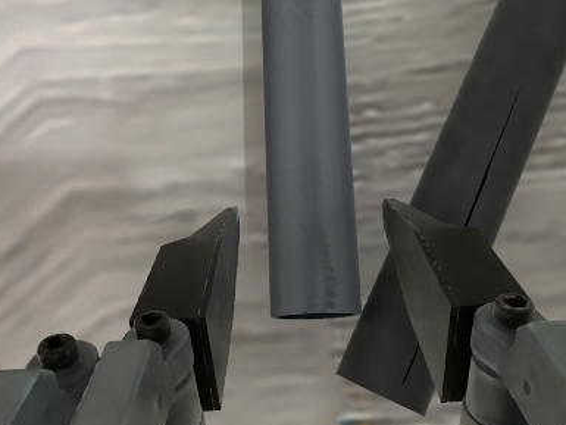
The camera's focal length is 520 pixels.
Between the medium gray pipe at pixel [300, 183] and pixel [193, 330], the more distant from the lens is the medium gray pipe at pixel [300, 183].
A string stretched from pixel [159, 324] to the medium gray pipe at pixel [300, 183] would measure 88 millimetres.
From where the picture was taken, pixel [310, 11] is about 170 millimetres away.
